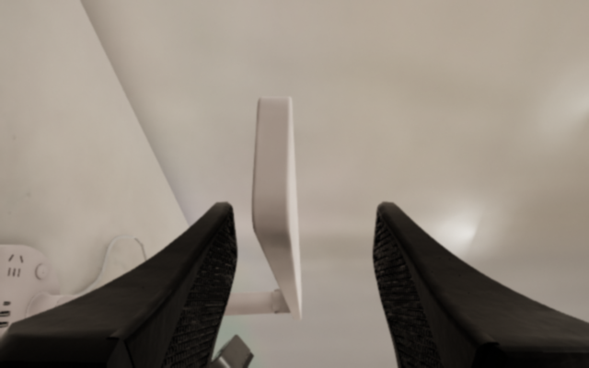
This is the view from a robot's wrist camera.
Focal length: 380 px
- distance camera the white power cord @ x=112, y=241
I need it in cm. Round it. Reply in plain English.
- About 59 cm from the camera.
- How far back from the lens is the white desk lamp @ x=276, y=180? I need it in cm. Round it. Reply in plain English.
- I'd say 8 cm.
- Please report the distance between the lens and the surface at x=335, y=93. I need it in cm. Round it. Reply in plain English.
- It's roughly 72 cm from the lens.
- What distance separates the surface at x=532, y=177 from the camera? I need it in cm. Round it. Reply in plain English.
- Depth: 86 cm.
